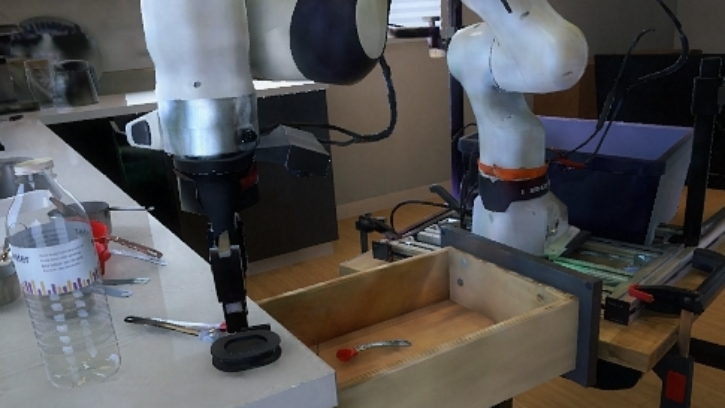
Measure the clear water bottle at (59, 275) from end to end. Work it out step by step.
Real size ≈ 18.7 cm
Opposite edges: (34, 173), (88, 388)
Apparent size = √((88 - 34)² + (388 - 173)²) = 222 px
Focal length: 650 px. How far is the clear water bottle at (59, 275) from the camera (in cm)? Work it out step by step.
Depth = focal length × real size / apparent size = 650 × 18.7 / 222 = 54.8 cm
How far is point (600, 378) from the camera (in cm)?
97.2
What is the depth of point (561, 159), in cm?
112.0
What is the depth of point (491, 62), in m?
1.033
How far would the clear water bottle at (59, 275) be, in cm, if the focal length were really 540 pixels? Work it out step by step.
Depth = focal length × real size / apparent size = 540 × 18.7 / 222 = 45.5 cm
